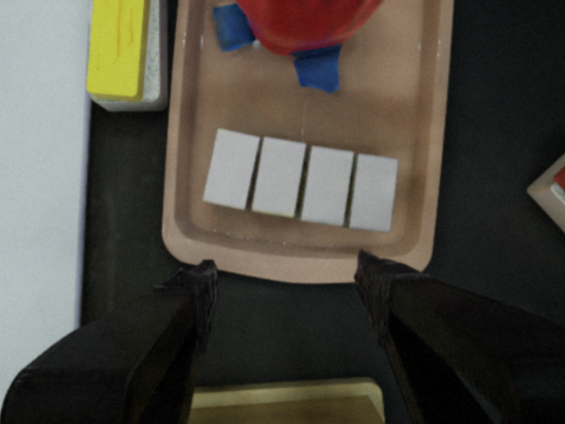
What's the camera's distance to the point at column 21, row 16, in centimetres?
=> 23.4
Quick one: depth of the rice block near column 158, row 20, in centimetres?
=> 22.5
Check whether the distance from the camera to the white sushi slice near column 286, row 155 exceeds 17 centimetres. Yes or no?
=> Yes.
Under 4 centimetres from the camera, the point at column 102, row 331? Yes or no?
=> No.
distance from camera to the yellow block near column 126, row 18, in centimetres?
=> 21.2
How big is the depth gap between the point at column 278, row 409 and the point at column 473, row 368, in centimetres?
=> 14.7
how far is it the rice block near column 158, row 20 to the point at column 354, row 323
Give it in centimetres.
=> 19.8
